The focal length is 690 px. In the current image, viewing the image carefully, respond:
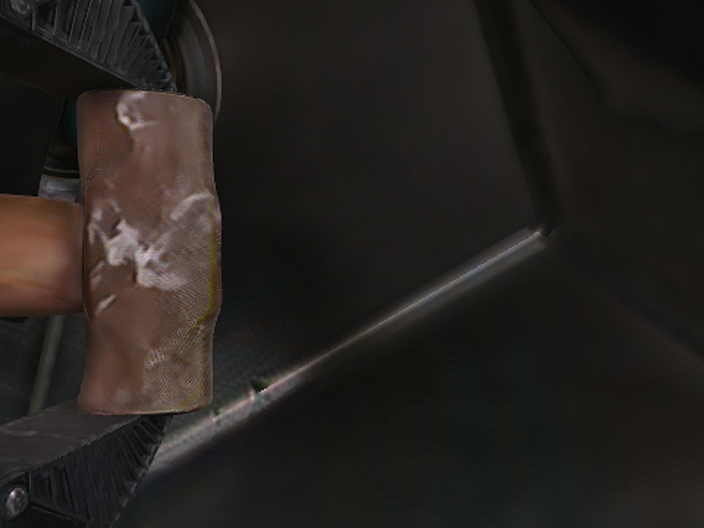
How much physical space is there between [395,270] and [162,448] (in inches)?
5.61

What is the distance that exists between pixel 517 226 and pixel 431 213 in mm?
51

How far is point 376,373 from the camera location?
13.11 inches

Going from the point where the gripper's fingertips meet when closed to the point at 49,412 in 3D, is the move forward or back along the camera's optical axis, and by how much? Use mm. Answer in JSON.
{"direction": "back", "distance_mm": 29}

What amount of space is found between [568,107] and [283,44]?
0.400 feet

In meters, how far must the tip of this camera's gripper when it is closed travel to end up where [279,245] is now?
0.122

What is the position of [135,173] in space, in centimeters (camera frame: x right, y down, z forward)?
(-4.9, -2.1, 16.2)

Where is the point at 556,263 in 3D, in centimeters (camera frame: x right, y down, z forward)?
(10.3, 0.0, 34.5)

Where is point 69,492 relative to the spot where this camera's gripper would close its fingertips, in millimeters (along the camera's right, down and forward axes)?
(1, 48, -59)

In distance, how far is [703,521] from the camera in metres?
0.219

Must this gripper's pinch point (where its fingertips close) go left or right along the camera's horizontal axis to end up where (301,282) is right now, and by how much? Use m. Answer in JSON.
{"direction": "right", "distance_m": 0.032}

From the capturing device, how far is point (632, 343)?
11.28 inches

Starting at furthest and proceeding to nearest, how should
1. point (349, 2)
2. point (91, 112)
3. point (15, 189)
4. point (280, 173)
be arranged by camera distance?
point (280, 173), point (349, 2), point (15, 189), point (91, 112)

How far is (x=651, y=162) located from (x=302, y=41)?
144 millimetres

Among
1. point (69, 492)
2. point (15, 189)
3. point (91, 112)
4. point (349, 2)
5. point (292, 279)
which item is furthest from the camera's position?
point (292, 279)

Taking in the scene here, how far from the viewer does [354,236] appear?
329 millimetres

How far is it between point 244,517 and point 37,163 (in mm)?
163

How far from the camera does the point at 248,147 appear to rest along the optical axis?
0.294m

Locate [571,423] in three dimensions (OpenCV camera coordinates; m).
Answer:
(0.086, 0.062, 0.268)

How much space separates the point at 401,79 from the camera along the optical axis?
0.992 ft

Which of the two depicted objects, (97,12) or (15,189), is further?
(15,189)

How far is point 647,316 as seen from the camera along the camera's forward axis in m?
0.294

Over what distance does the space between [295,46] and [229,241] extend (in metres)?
0.088

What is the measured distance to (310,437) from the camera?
12.46 inches

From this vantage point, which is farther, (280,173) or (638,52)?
(280,173)

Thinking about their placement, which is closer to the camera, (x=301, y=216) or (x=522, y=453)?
(x=522, y=453)

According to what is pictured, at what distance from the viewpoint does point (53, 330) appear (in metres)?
0.288
